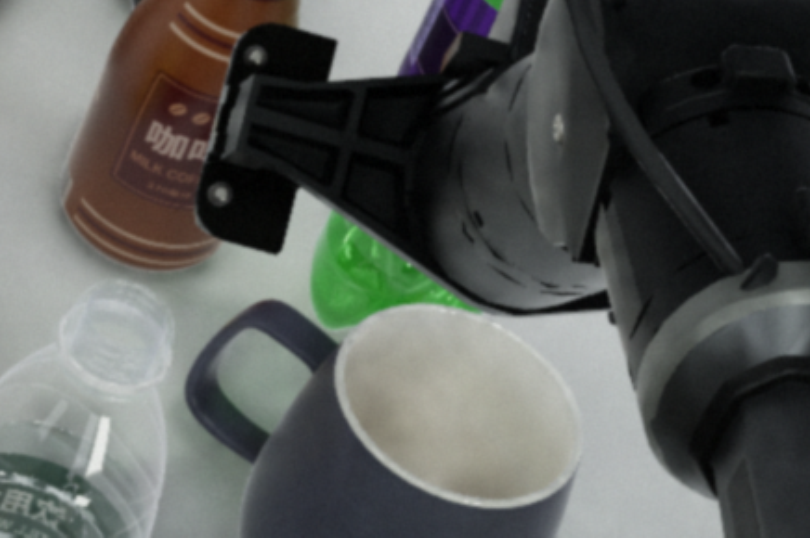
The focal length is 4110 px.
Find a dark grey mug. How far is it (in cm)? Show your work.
Pixel: (472, 412)
Opposite edges: (195, 418), (581, 418)
Apparent size = 581 − 195 = 386 px
Real size ≈ 12.3 cm
Distance = focal length × real size ÷ apparent size = 4110 × 12.3 ÷ 386 = 131.0 cm
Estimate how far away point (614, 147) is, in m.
0.823
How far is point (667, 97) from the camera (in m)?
0.827
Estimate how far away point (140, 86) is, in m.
1.272
